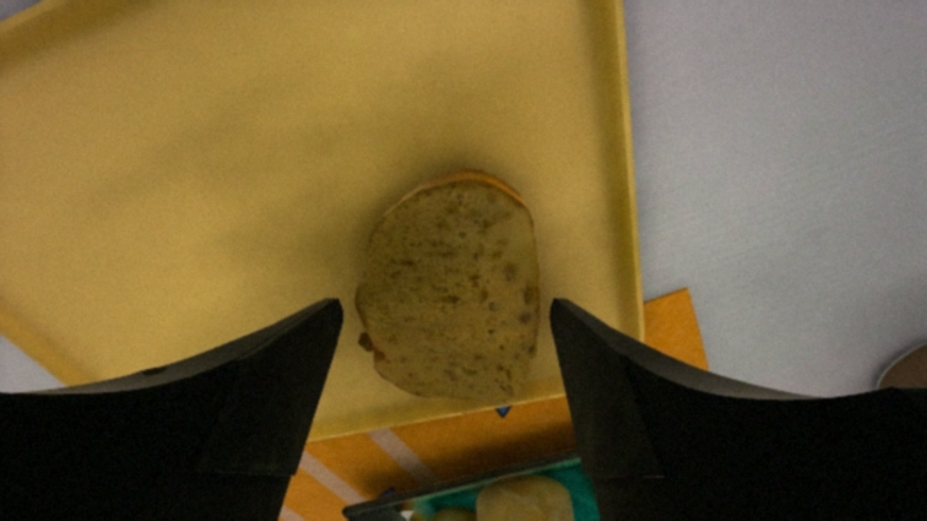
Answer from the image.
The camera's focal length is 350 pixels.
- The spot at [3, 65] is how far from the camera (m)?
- 0.122 metres
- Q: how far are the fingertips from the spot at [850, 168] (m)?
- 0.171 metres
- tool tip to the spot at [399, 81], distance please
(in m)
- 0.081 metres
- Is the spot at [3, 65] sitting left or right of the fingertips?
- left
